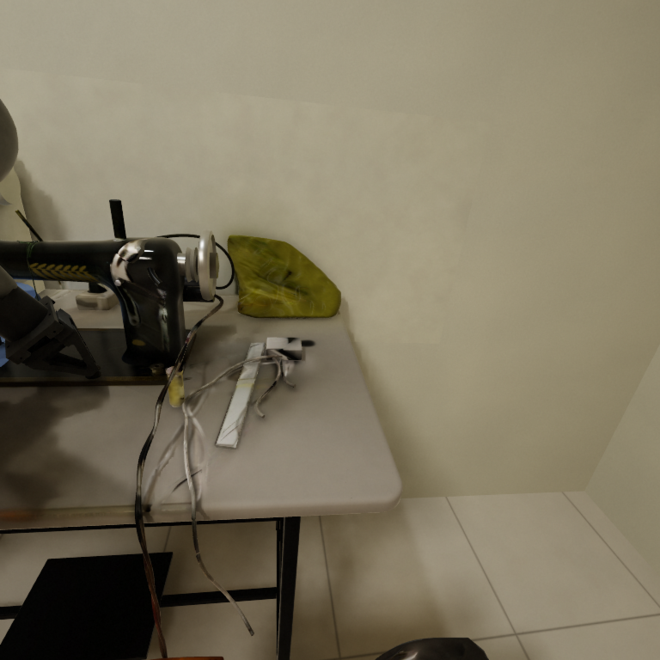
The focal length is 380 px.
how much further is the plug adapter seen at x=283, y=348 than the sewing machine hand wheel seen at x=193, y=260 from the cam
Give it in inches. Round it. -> 4 inches
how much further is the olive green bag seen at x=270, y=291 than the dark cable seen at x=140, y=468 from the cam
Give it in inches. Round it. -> 18 inches
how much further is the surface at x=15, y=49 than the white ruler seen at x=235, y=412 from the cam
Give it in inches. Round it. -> 6 inches
